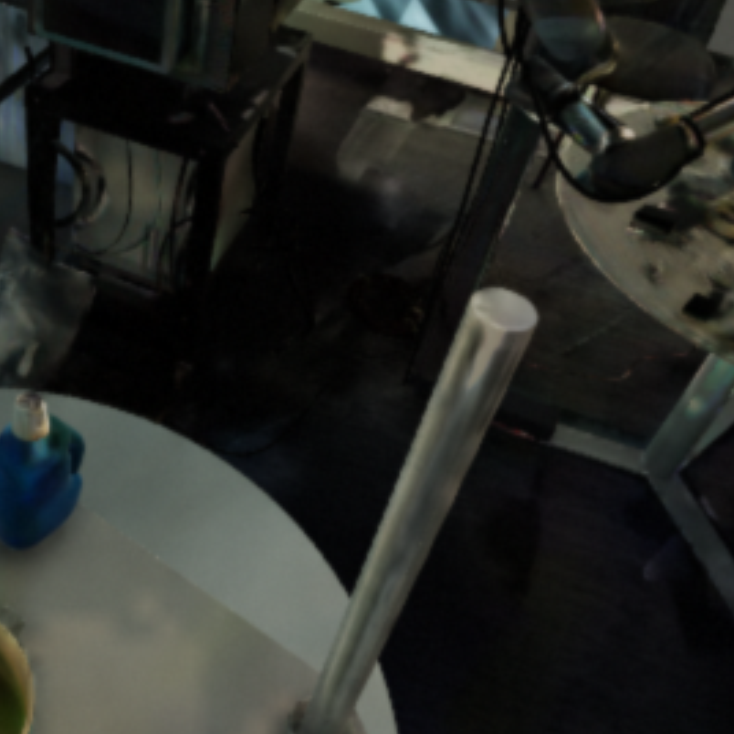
| farther object (point (171, 212) | the blue bottle near (31, 472)) | Point (171, 212) |
| farther from viewpoint point (204, 45) vs point (346, 647) | Point (204, 45) |
| 3D dist point (56, 78) to the blue bottle near (31, 472) | 1.6 metres |
| farther item, point (56, 78) vs point (132, 623) | Point (56, 78) |
| depth of point (228, 716) | 0.6 metres |
| point (346, 647) ↔ point (204, 45) distance | 1.6 metres |
